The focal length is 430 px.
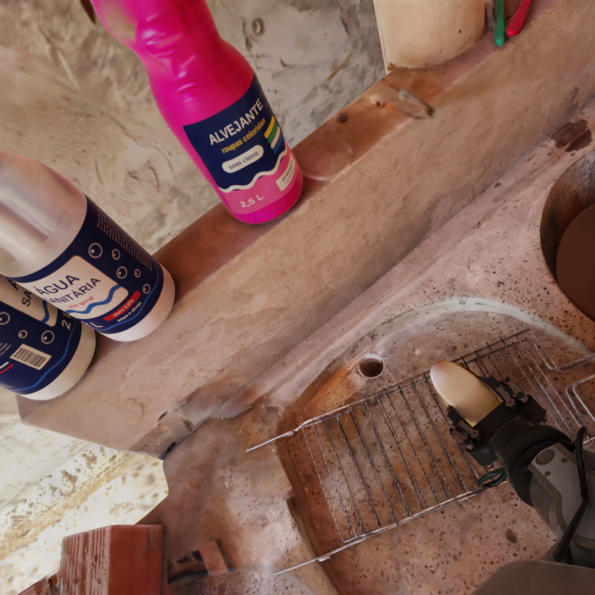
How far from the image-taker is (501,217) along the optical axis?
742 mm

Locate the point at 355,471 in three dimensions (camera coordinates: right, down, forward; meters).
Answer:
(0.088, 0.266, 0.664)

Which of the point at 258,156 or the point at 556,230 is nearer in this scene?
the point at 258,156

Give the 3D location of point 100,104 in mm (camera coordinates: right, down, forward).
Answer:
(-382, -375, 842)

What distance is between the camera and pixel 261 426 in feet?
2.329

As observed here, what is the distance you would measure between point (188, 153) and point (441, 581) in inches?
23.60

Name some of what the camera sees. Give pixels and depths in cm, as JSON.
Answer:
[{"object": "wire grill rack", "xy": [375, 531], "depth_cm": 57.4}, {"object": "white bleach bottle", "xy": [68, 233], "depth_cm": 38.1}, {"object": "pink bottle", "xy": [177, 32], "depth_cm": 35.4}]

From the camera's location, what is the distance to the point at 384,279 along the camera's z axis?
74.7cm

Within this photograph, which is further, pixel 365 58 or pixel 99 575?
pixel 365 58

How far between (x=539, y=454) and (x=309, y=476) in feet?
1.322

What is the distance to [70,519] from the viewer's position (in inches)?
61.51

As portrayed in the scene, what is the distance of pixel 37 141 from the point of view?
2.733 ft

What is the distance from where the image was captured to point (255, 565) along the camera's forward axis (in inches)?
24.23

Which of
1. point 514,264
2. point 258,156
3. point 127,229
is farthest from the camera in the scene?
point 127,229

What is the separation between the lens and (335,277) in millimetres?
669

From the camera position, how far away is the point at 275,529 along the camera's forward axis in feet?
2.059

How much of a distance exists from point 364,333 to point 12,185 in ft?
1.745

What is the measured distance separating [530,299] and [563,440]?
321mm
